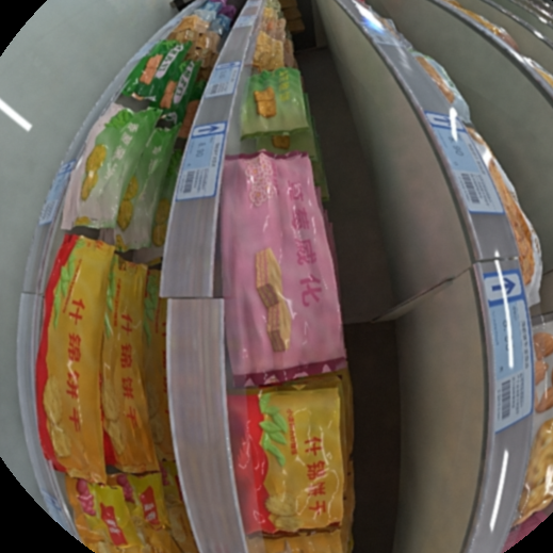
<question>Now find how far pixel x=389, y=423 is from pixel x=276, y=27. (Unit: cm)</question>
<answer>Roughly 88.4 cm.</answer>
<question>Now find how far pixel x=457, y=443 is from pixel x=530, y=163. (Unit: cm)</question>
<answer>Roughly 33.6 cm.</answer>
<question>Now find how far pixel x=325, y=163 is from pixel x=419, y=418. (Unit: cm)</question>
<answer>Roughly 61.9 cm.</answer>
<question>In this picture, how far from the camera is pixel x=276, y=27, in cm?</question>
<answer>Roughly 33.9 cm.</answer>
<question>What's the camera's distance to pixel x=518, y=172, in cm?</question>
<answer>Roughly 20.2 cm.</answer>
